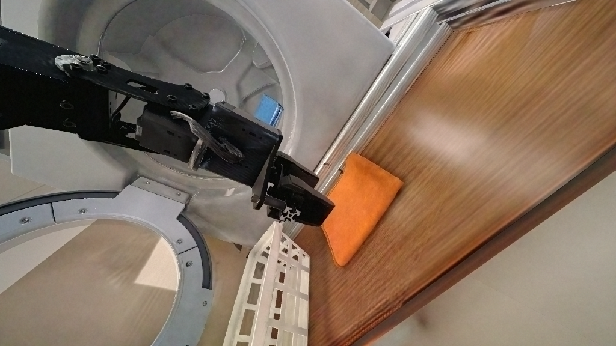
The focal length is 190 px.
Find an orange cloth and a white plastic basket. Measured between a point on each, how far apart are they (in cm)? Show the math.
Orange cloth: at (358, 179), depth ≈ 22.3 cm
White plastic basket: at (299, 282), depth ≈ 22.1 cm
Offset in the image plane ≈ 13.8 cm
Depth offset = 22.3 − 22.1 = 0.2 cm
Distance = √(offset in the image plane² + depth offset²) = √(13.8² + 0.2²) = 13.8 cm
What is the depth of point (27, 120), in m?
0.10
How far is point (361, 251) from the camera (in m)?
0.18
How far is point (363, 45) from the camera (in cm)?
20.9
